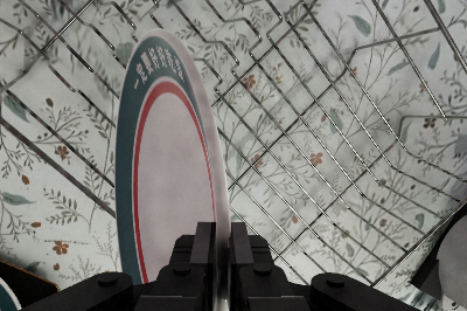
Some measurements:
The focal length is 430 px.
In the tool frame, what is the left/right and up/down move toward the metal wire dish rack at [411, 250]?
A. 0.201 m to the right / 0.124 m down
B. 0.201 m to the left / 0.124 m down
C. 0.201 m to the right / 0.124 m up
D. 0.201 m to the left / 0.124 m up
A
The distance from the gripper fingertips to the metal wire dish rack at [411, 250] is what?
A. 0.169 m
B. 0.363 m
B
